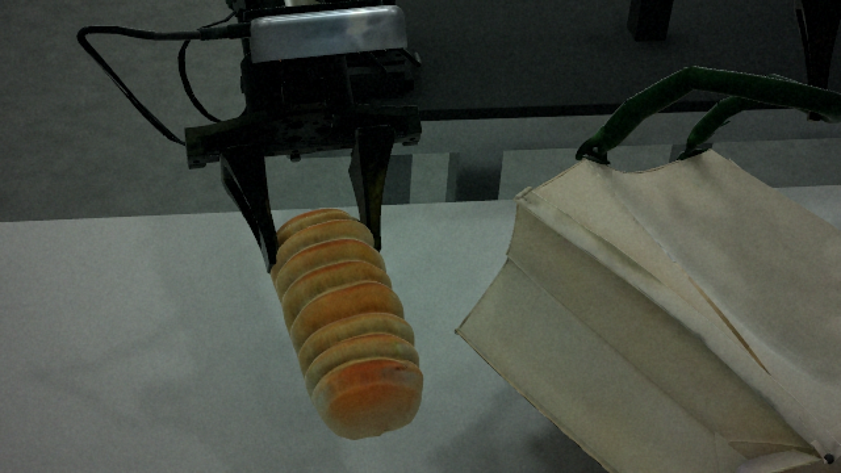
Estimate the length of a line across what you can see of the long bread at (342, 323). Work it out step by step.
Physical size ≈ 6.5 cm
Edge pixels: (291, 340), (401, 304)
Apparent size = √((401 - 291)² + (340 - 304)²) = 116 px
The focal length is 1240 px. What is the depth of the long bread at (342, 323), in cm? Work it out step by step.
Depth = focal length · physical size / apparent size = 1240 · 6.5 / 116 = 69.5 cm
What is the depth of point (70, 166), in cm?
237.2
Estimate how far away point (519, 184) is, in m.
2.410
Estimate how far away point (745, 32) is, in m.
1.169
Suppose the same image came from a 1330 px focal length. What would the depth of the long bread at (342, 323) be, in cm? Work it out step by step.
Depth = focal length · physical size / apparent size = 1330 · 6.5 / 116 = 74.5 cm
